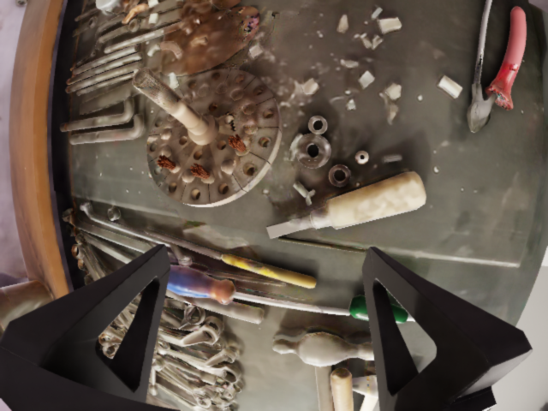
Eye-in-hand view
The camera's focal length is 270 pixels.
What width must the gripper clear to close on the bearing at 314,161?
A) 0.030 meters
B) 0.053 meters
C) 0.091 meters
A)
